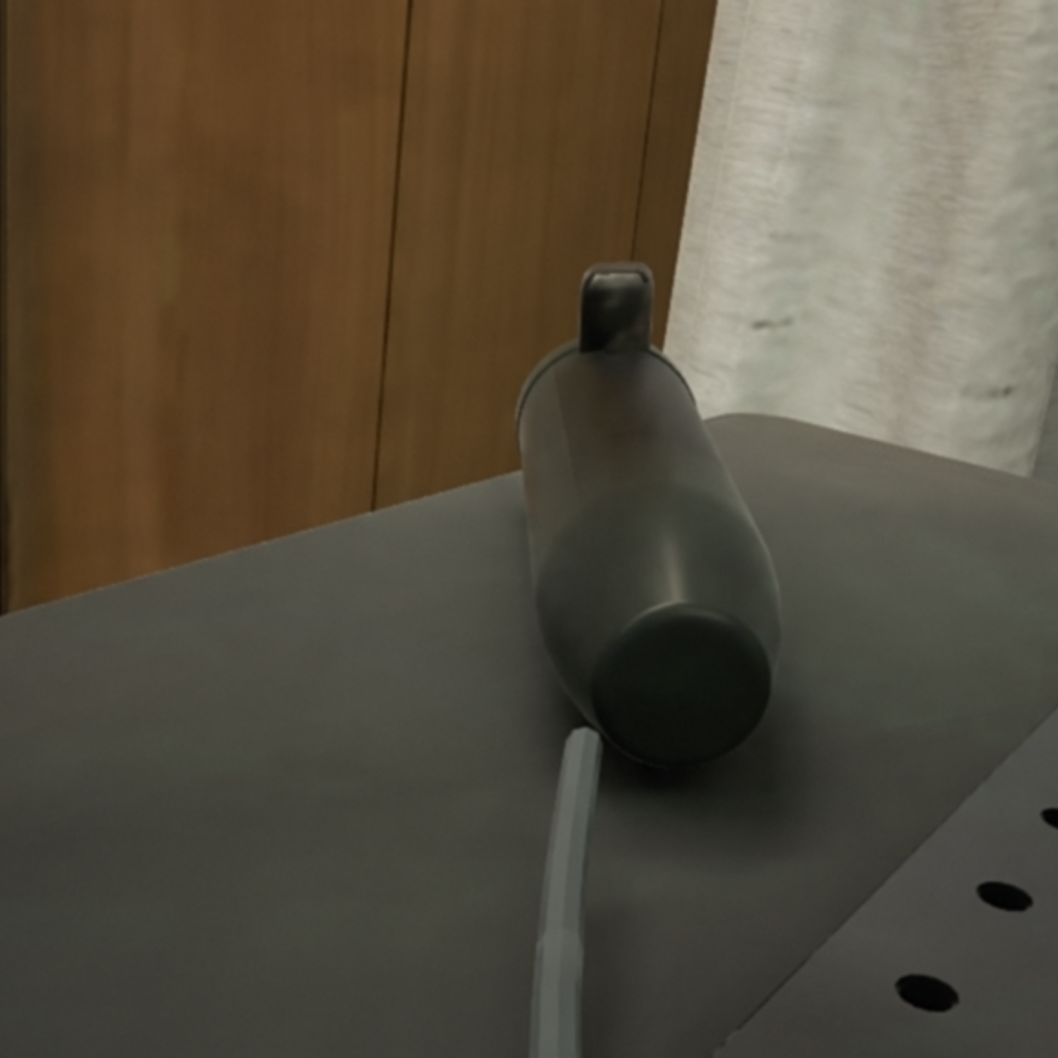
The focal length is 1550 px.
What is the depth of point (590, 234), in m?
1.642
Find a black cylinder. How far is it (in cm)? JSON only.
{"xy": [693, 579], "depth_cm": 21.5}
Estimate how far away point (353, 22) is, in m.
1.395
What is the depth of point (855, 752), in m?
0.248
